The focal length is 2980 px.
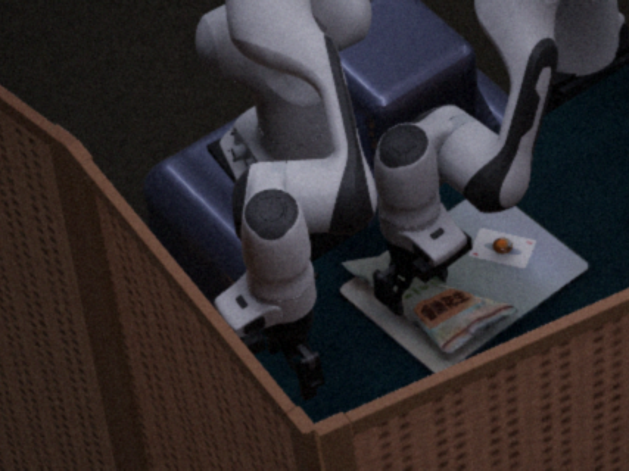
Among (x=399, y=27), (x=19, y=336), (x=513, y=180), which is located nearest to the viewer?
(x=19, y=336)

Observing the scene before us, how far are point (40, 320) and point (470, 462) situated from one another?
2.368 feet

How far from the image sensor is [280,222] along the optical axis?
3.76m

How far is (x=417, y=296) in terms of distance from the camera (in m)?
4.31

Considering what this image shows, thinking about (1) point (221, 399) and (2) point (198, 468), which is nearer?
(1) point (221, 399)

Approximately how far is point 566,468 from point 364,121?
1.49 meters

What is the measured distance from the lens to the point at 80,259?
3.39m

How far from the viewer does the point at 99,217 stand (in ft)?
10.77

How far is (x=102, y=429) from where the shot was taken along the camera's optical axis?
3700 millimetres

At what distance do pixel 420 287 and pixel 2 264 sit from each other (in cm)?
88.1

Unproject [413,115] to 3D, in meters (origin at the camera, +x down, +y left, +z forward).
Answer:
(-0.187, -0.154, 4.644)

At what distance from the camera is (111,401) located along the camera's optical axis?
3.59m

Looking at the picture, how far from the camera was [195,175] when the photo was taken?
5008 mm

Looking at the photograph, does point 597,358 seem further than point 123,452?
No

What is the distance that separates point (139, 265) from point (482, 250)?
1.25 meters

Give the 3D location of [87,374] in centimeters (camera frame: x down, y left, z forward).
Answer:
(16.9, 27.6, 362.4)

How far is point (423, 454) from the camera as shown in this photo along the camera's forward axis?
307.5 centimetres

